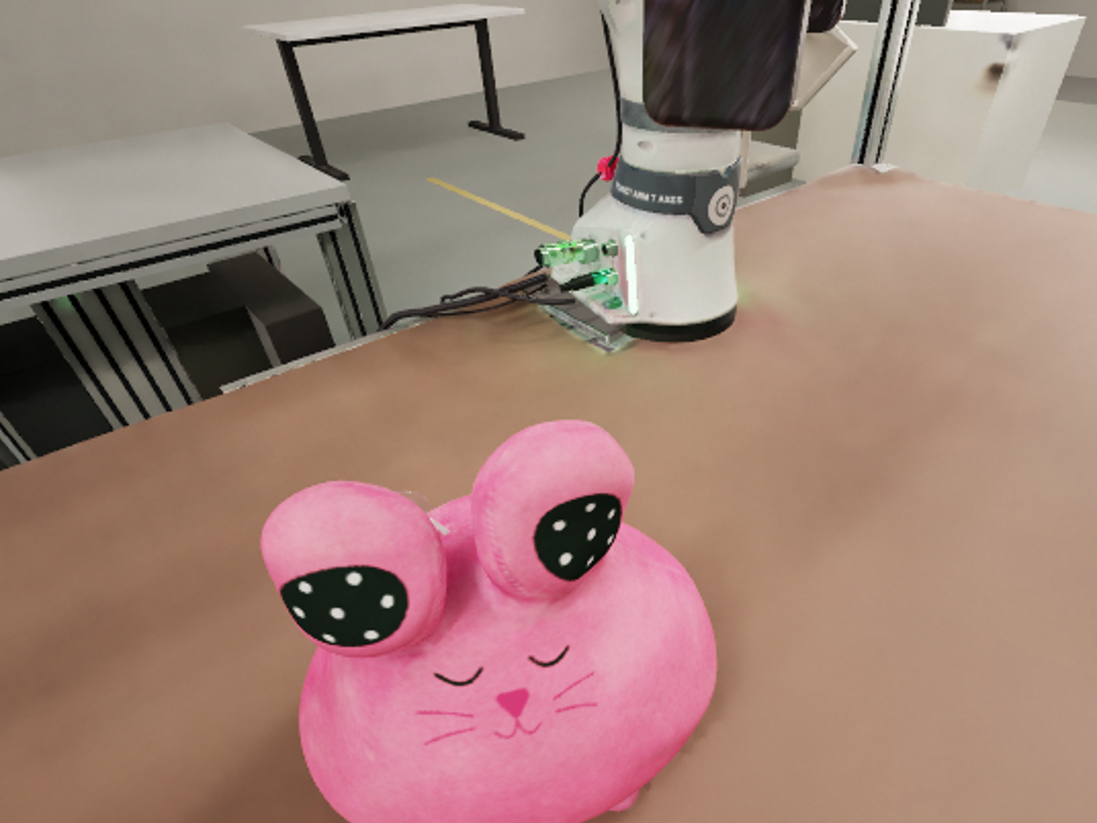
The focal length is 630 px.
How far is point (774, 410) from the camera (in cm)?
56.4
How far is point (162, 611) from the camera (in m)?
0.415
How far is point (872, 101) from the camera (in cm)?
102.8
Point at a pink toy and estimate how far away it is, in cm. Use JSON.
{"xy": [557, 662], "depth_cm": 23.5}
